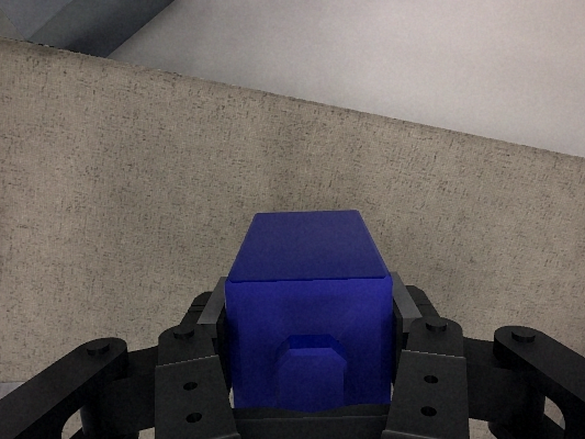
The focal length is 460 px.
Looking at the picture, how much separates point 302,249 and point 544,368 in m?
0.074

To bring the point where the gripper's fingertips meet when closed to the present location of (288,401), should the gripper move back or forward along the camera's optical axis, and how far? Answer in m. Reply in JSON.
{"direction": "back", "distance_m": 0.043}

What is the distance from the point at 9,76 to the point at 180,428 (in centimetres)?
21.1

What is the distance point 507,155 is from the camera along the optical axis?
0.221 metres

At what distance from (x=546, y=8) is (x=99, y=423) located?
0.939 feet

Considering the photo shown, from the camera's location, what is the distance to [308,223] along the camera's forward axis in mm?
175

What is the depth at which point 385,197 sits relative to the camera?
227 millimetres

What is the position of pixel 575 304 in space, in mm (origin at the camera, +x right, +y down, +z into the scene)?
(149, 45, 238)

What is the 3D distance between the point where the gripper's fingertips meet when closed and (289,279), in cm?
3.4

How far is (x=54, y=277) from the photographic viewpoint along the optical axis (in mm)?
243

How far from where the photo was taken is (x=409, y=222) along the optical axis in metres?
0.230

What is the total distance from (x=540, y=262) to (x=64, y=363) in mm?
221

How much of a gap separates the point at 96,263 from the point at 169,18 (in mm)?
140

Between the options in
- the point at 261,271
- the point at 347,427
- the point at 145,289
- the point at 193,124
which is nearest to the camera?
the point at 347,427

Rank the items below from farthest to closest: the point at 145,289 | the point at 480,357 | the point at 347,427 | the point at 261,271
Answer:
the point at 145,289, the point at 261,271, the point at 480,357, the point at 347,427

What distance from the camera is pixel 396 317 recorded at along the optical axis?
11.7cm

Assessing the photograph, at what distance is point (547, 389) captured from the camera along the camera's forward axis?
0.291ft

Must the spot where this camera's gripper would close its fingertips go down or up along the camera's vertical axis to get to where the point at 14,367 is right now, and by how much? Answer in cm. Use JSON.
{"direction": "down", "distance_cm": 5.2}

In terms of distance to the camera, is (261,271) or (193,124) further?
(193,124)

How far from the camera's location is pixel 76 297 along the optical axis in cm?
24.6

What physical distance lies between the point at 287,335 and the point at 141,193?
5.52 inches

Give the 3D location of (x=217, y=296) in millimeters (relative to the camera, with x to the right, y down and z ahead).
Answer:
(-22, 23, 136)

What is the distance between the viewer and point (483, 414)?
10.4cm

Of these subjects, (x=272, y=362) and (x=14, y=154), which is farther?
(x=14, y=154)

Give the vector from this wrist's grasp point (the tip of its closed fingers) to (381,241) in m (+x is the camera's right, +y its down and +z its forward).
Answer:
(0.039, -0.017, 0.081)

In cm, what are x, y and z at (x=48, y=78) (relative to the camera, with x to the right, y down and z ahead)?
(-11.3, -6.6, 21.9)

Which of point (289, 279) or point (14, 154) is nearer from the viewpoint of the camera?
point (289, 279)
